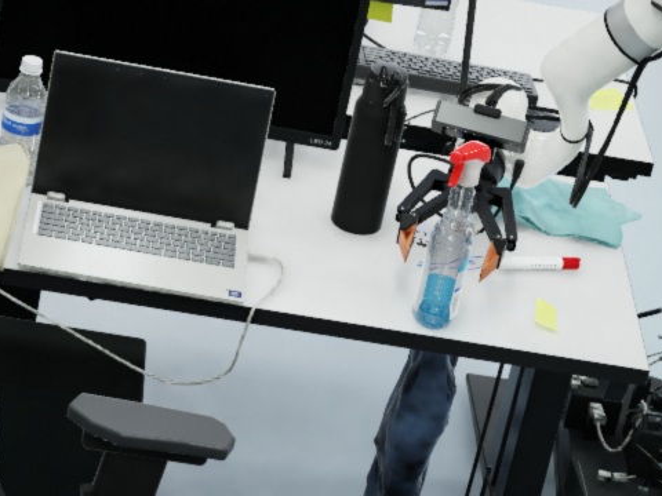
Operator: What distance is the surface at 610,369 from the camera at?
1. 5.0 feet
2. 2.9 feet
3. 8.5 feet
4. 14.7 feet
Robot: 4
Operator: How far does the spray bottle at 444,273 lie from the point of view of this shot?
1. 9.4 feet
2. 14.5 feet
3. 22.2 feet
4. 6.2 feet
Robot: 2
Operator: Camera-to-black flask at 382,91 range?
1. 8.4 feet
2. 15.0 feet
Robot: 2
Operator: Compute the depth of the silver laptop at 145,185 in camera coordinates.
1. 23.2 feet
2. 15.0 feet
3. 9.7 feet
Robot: 2
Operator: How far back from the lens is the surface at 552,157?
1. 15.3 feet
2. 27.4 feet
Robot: 1
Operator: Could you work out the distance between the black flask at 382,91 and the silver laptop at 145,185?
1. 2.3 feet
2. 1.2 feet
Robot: 2
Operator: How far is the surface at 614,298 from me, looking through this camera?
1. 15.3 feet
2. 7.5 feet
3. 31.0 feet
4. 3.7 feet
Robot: 1
